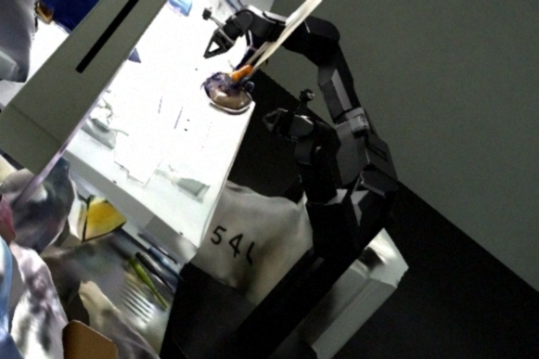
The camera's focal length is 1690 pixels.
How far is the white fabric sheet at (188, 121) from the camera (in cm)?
493.5
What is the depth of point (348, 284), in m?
5.640
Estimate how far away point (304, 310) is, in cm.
513.5
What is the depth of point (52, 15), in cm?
479.1
